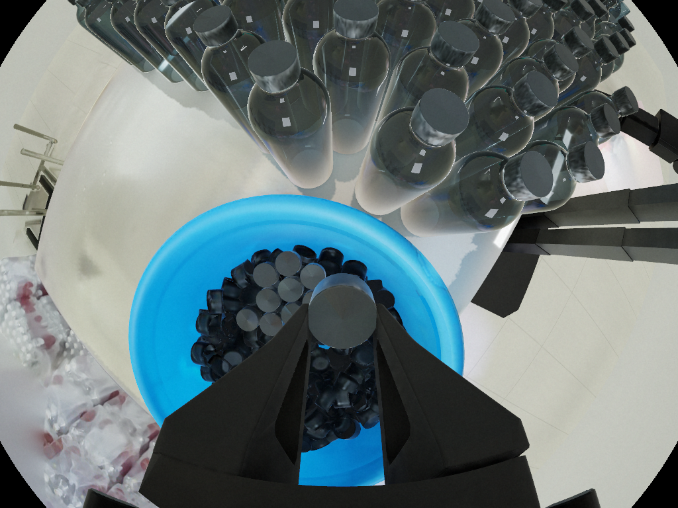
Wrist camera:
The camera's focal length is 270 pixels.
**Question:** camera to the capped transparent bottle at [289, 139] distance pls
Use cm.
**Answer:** 17.1cm

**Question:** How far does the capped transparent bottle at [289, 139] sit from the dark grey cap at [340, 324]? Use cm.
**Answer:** 13.2cm

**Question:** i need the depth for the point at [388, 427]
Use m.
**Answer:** 0.079m

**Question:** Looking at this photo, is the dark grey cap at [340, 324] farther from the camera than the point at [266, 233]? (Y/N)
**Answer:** N

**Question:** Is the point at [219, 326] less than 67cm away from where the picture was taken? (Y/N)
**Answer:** Y

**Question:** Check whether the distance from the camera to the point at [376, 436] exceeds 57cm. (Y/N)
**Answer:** N

